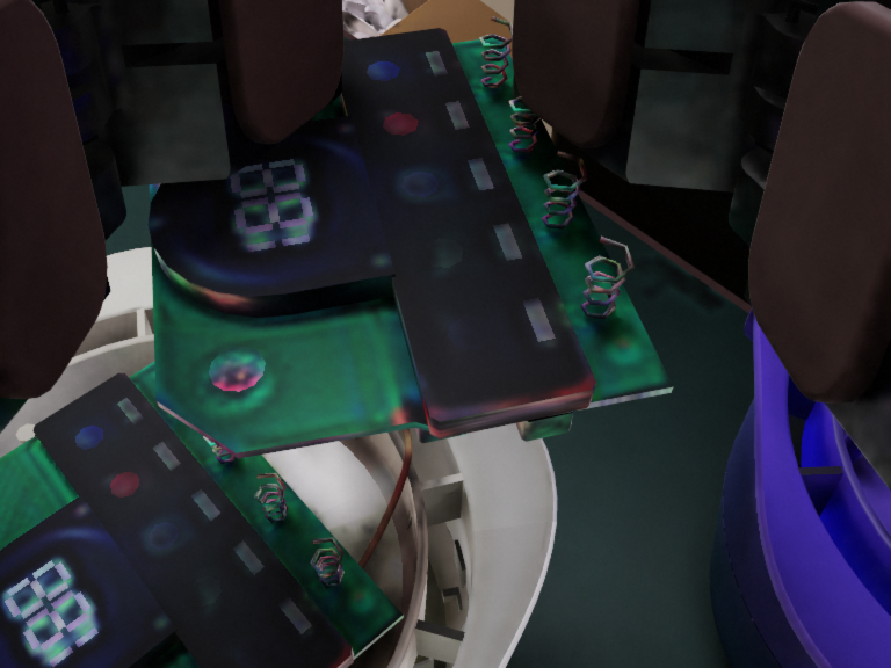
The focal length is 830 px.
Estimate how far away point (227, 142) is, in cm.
10.8
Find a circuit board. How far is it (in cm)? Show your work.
Position in the image: (342, 297)
Edges: (152, 287), (589, 216)
Size in pixels = √((589 - 152)² + (287 - 216)²) = 443 px
True size ≈ 6.7 cm
Depth = focal length · true size / size in pixels = 830 · 6.7 / 443 = 12.6 cm
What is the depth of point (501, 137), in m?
0.141
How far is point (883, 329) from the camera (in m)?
0.061
